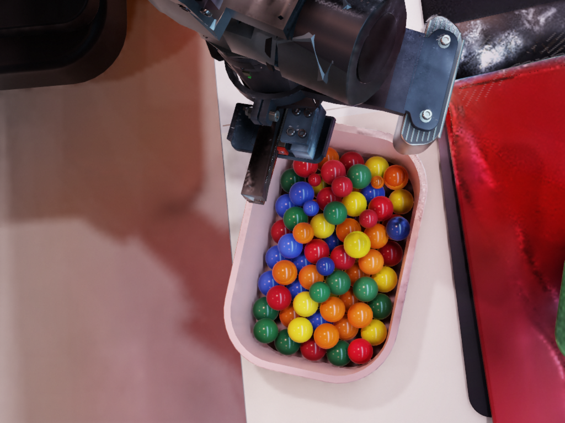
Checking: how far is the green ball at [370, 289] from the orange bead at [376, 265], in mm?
roughly 16 millimetres
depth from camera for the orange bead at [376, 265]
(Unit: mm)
Looks like 1054 millimetres.
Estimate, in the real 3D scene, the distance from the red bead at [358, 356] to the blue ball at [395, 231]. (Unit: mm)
I'd say 87 millimetres.
